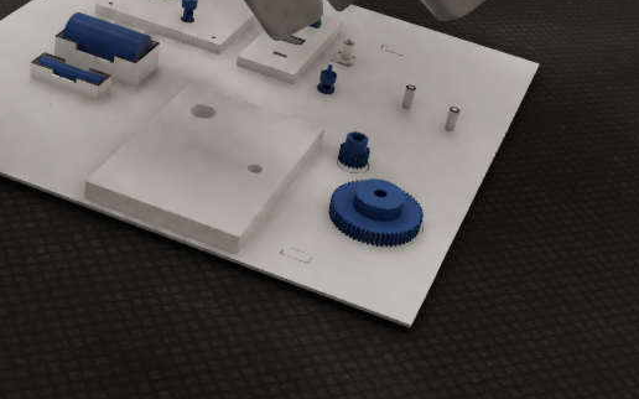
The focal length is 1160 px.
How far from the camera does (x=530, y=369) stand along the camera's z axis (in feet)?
2.195

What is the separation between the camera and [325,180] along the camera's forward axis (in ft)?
2.560

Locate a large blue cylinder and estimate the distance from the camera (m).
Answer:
(103,43), 0.834 m

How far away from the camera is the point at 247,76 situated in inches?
34.59

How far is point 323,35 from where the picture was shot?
36.91 inches

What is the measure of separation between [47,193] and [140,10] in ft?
0.792

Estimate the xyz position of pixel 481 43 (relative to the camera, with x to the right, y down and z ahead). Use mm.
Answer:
(140, -135, 1010)

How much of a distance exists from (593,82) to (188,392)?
52.2cm

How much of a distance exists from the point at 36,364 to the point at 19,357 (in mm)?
11

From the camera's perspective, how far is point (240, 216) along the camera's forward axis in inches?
27.84

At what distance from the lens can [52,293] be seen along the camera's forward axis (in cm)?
65.4

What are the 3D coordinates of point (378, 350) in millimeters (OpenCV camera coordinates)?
(33, 85, 661)

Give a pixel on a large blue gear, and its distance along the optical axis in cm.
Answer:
(386, 212), 73.1 cm

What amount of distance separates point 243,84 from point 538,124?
0.233 meters

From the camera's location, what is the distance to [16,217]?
0.704 m

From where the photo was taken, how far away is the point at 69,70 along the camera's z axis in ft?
2.682
